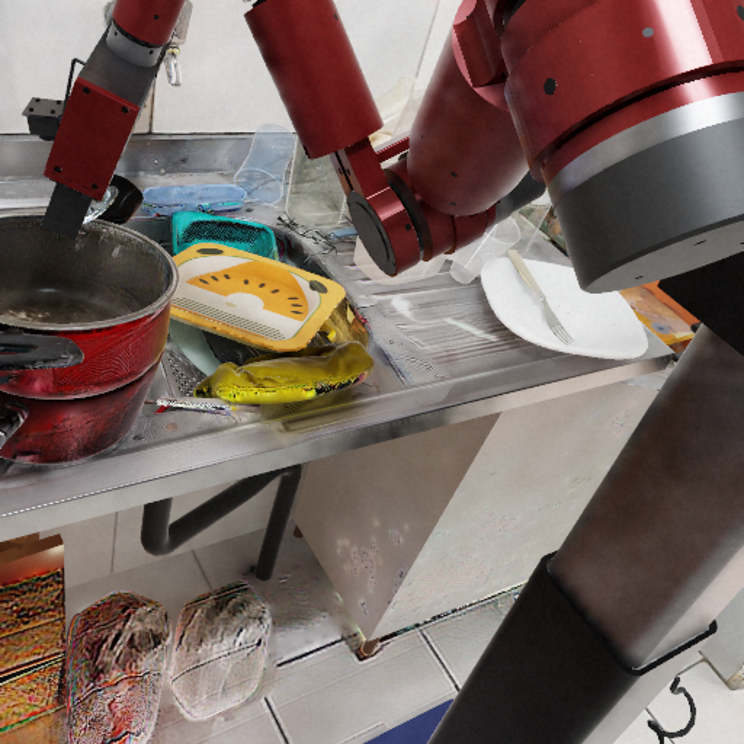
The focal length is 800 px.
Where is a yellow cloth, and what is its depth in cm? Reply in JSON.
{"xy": [249, 387], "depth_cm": 78.7}
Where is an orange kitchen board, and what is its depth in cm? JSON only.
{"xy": [217, 285], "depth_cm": 98.0}
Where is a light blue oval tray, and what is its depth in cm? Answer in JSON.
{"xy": [159, 204], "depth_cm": 103.3}
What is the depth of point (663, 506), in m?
0.787
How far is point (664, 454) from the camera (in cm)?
77.5
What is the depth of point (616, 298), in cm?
114.3
